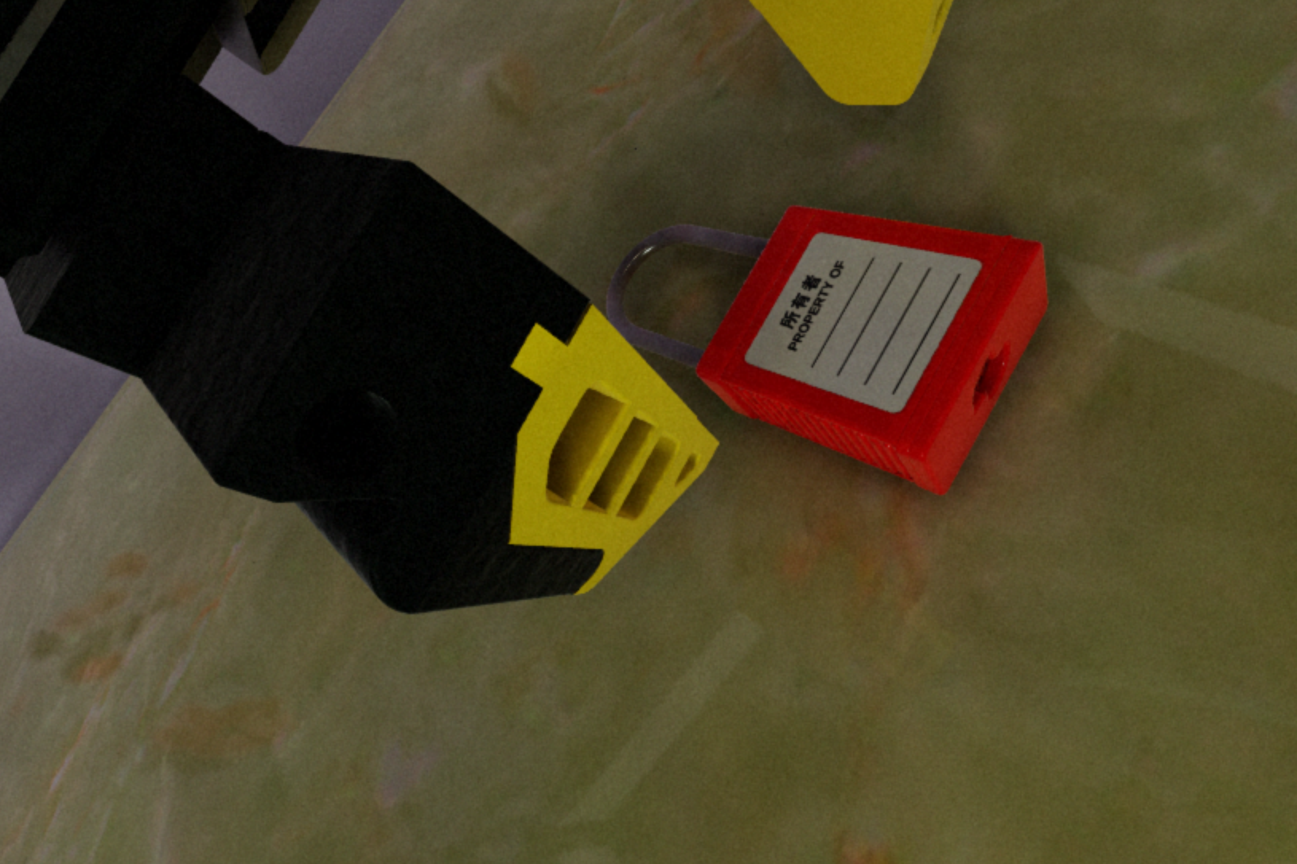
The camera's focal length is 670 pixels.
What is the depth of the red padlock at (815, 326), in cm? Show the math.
True size ~ 4.0 cm
Endpoints: (775, 426), (861, 214)
Size in the image = sqrt((861 - 775)**2 + (426 - 214)**2) = 229 px
Distance = focal length * true size / size in the image = 670 * 4.0 / 229 = 11.7 cm
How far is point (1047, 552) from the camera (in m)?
0.102
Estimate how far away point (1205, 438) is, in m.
0.096
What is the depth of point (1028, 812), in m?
0.092
